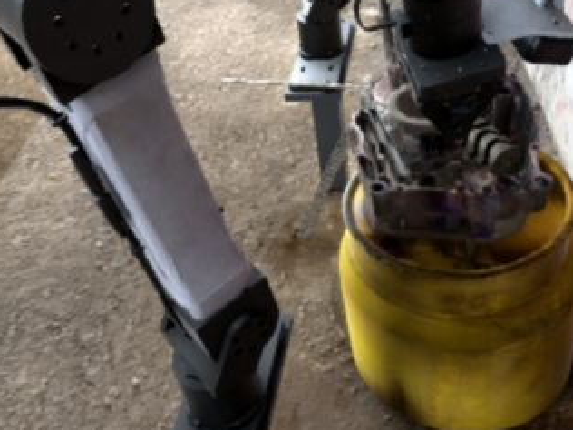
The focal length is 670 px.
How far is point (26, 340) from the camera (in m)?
1.00
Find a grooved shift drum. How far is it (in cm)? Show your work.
Position in the image: (503, 155)
Endpoints: (480, 163), (505, 136)
Size in the image = sqrt((505 - 480)^2 + (163 - 136)^2) = 37 px
Physical size: about 3.6 cm
Depth = focal length * physical size / size in the image = 670 * 3.6 / 37 = 65.2 cm
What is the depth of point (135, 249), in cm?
42.8
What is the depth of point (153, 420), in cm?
86.2
